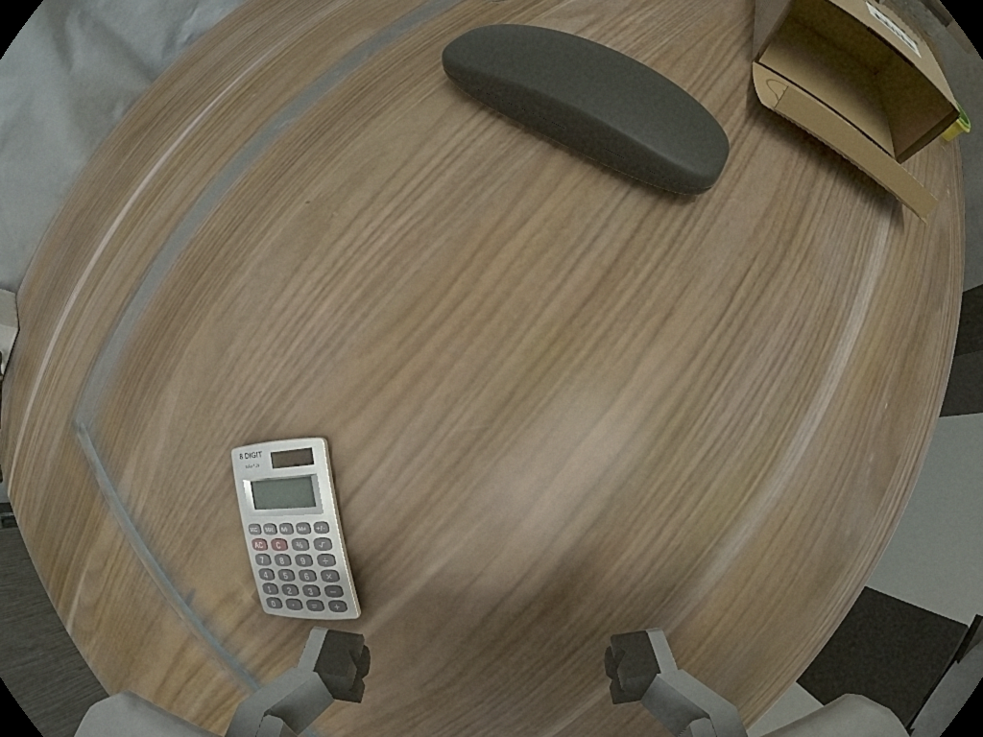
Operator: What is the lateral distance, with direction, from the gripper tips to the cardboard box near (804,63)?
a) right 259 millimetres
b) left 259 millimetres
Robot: a
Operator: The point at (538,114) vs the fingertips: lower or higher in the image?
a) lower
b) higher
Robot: b
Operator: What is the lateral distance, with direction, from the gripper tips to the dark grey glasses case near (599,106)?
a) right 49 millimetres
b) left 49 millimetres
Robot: a
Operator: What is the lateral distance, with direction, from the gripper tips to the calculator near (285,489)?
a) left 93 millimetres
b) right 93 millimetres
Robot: a
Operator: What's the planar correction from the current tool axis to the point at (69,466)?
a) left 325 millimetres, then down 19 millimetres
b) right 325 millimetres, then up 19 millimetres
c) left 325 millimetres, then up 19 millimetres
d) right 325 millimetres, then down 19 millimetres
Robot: a
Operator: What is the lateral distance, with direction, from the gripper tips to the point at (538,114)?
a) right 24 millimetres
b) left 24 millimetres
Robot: a
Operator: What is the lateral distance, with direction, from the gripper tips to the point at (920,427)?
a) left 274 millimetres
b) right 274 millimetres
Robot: b
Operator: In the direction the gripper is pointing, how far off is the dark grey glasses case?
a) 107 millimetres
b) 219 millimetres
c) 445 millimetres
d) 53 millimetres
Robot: a
